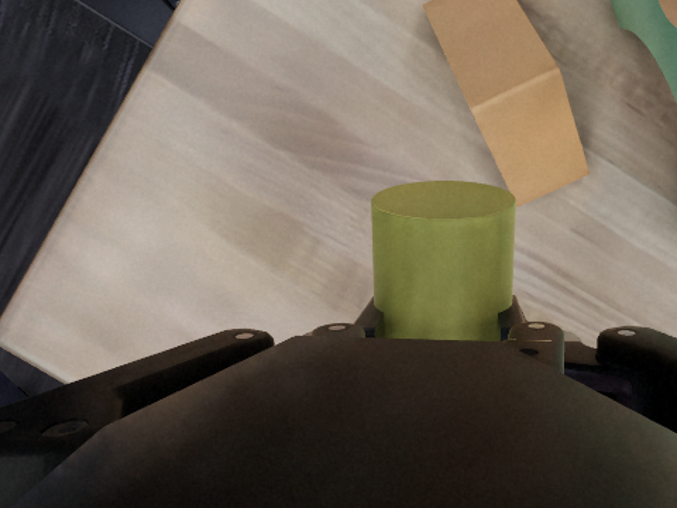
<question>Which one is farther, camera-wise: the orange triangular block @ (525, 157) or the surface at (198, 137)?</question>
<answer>The surface at (198, 137)</answer>
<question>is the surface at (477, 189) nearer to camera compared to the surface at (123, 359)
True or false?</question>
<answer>True</answer>
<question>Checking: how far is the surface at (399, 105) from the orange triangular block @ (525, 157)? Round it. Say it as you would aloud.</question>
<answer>Seven centimetres</answer>
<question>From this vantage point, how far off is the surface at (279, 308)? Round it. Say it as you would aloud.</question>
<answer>Thirty-two centimetres</answer>
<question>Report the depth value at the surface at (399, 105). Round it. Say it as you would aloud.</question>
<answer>Twenty-eight centimetres</answer>
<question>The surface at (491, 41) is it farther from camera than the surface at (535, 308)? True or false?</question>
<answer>False</answer>
